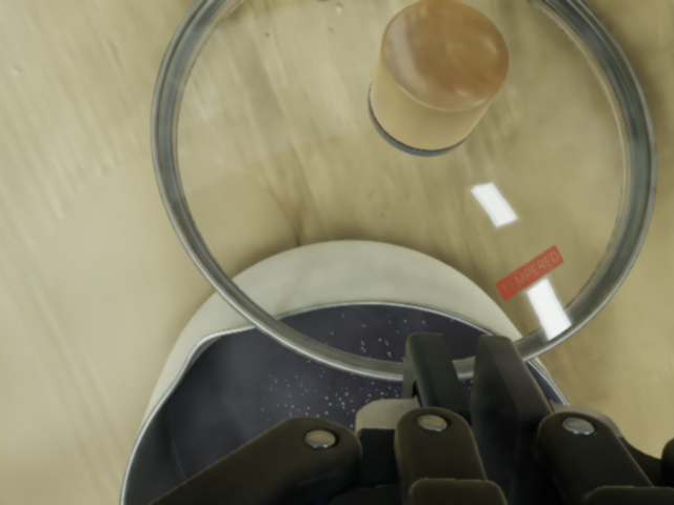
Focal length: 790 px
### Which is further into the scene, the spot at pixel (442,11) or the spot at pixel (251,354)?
The spot at pixel (251,354), by depth.

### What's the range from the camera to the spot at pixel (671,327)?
Maybe 342 mm.

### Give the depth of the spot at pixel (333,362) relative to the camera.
Close to 230 mm.

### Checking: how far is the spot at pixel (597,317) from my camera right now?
Around 339 mm.

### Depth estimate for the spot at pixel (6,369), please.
It's about 332 mm away.

